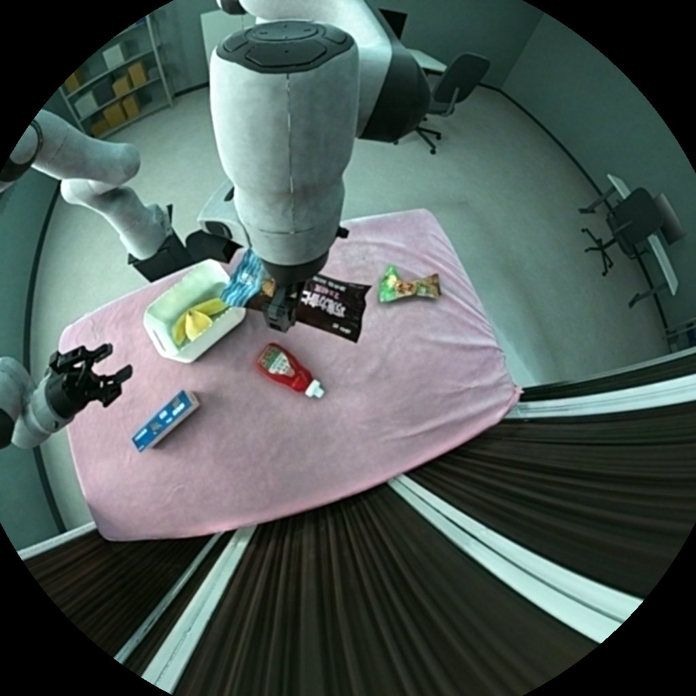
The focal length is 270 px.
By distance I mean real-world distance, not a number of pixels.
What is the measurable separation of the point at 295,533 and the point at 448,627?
57.7cm

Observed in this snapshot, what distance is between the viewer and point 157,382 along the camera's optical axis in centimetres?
59.0

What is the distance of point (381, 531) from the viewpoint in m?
0.447

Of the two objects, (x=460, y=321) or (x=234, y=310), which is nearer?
(x=234, y=310)

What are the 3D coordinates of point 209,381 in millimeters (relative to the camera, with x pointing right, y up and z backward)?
(-352, -85, -613)

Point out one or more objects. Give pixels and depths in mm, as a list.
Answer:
- blue cookie box [165, 420]: 521 mm
- red ketchup bottle [296, 376]: 607 mm

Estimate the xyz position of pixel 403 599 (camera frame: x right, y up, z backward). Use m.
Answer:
(0.074, -0.334, -0.240)

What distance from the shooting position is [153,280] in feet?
2.547

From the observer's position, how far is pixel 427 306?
0.740 m

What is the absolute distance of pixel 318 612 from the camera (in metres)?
0.269

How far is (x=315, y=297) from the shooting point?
360mm

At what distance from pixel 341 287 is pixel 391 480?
51.1cm

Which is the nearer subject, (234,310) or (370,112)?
(370,112)

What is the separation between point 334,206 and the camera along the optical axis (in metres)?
0.176

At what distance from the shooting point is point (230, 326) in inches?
24.72

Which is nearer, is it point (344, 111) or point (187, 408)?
point (344, 111)

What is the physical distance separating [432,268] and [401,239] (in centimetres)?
13.3

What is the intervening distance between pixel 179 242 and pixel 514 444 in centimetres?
133.8
